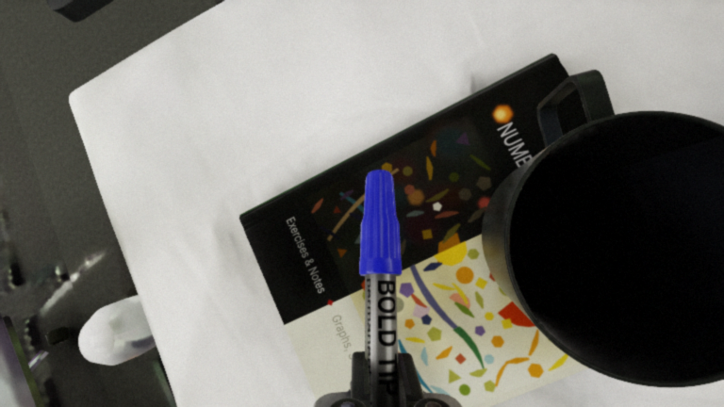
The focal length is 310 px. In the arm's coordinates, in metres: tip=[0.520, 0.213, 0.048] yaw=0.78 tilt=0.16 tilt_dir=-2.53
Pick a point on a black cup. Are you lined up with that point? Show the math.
Black cup: at (617, 243)
Going straight down, the gripper lands at: (393, 308)
Error right in the picture ≈ 0.155 m
Error up in the picture ≈ 0.052 m
Picture right, in the arm's axes = (cos(yaw), sin(yaw)) = (cos(0.78), sin(0.78)) = (0.711, 0.703)
Picture up, in the arm's axes = (-sin(yaw), cos(yaw)) = (-0.703, 0.711)
Move = error right · picture right + error up · picture up = 0.155 · (0.711, 0.703) + 0.052 · (-0.703, 0.711) = (0.074, 0.146) m
New position = tip + move = (0.520, 0.213) + (0.074, 0.146) = (0.594, 0.359) m
Distance to move = √(0.074² + 0.146²) = 0.164 m
Lined up (within 0.02 m)? 0.164 ≥ 0.02, so no
